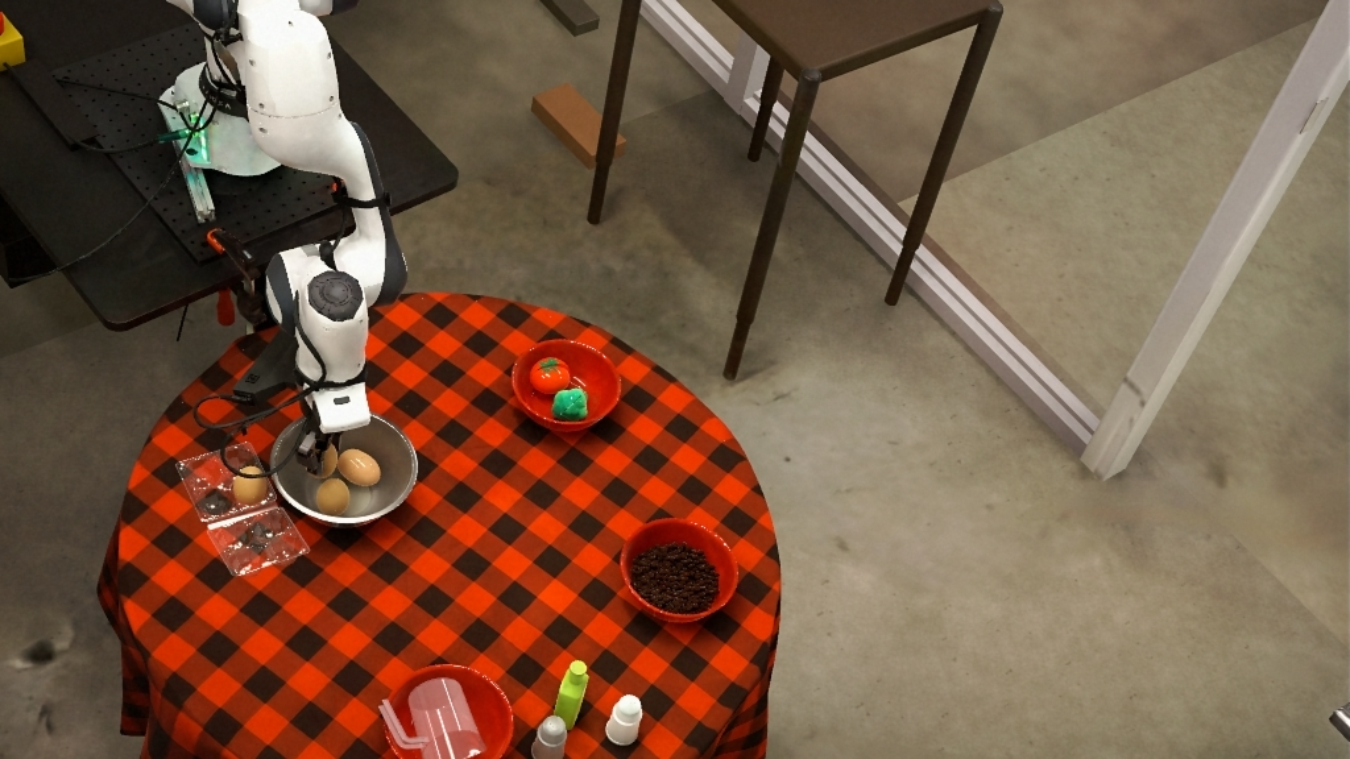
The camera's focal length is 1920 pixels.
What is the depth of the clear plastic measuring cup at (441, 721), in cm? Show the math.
Actual size ≈ 10.1 cm
Edges: (396, 741), (469, 710)
Size in pixels = √((469 − 396)² + (741 − 710)²) = 79 px
Distance from the camera = focal length × actual size ÷ size in pixels = 1920 × 10.1 ÷ 79 = 245.5 cm
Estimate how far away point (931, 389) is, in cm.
400.5
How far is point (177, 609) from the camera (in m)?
2.501
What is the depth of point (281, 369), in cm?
248.8
